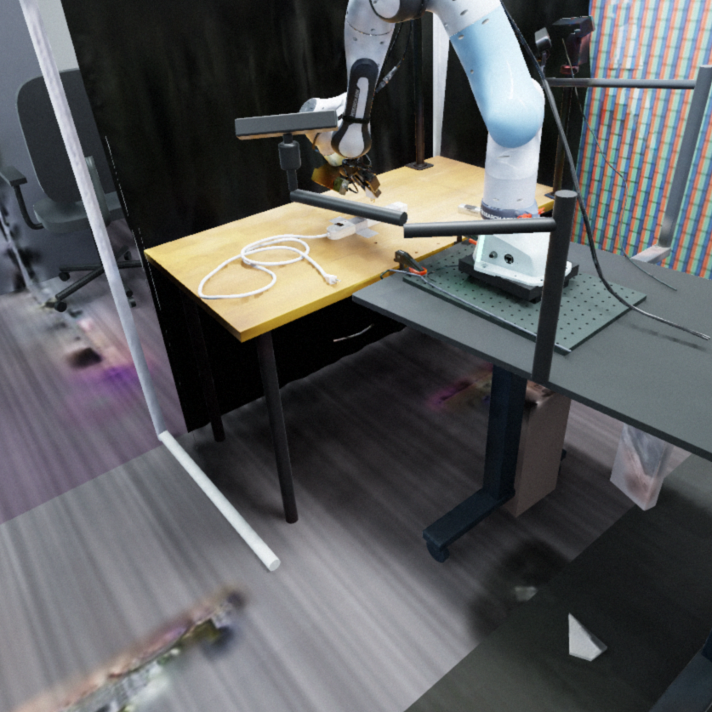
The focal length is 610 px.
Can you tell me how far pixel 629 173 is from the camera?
1903 millimetres

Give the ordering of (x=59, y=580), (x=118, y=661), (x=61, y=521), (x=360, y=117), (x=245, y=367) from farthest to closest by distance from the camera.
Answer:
(x=245, y=367) > (x=61, y=521) > (x=59, y=580) > (x=118, y=661) > (x=360, y=117)

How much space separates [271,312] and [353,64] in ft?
1.924

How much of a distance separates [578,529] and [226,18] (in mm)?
1765

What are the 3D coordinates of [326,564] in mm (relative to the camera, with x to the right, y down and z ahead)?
(-86, 586, 1736)

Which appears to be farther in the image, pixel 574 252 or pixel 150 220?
pixel 150 220

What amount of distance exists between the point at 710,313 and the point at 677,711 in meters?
0.815

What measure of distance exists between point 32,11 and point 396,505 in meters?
1.647

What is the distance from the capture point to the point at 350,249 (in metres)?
1.678

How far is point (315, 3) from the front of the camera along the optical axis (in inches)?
70.77

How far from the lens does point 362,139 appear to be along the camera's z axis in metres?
1.451

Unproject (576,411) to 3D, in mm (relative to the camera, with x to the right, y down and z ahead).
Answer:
(784, 195, 2216)

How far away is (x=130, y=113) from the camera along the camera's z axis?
1.600 m

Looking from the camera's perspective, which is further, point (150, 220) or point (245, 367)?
point (245, 367)

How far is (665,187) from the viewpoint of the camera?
6.018 feet

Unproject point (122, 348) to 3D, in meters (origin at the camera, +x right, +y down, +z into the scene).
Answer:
(-1.058, -0.035, 2.696)

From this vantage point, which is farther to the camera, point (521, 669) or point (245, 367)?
point (245, 367)

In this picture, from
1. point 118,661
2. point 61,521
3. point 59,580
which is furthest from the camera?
point 61,521

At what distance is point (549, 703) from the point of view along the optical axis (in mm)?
1421

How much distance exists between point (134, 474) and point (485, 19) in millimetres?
1710

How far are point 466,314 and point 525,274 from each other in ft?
0.501

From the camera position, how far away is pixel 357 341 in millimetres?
2549

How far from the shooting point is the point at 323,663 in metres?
1.509
